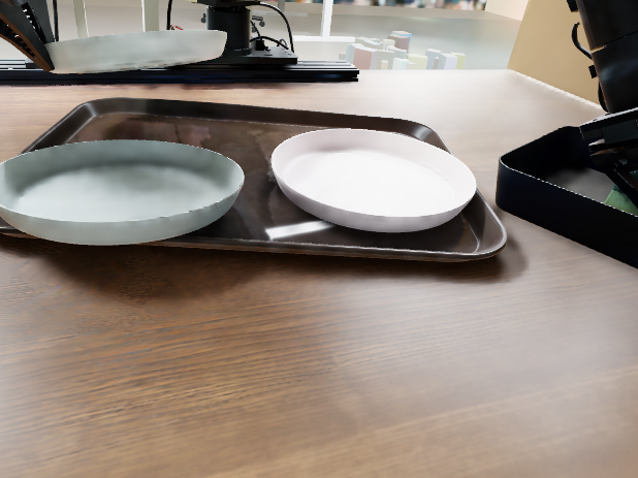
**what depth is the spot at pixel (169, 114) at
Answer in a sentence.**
The depth is 58 centimeters.

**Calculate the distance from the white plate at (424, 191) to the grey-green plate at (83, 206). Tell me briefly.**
29 centimeters or so.

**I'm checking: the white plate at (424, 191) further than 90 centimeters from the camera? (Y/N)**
N

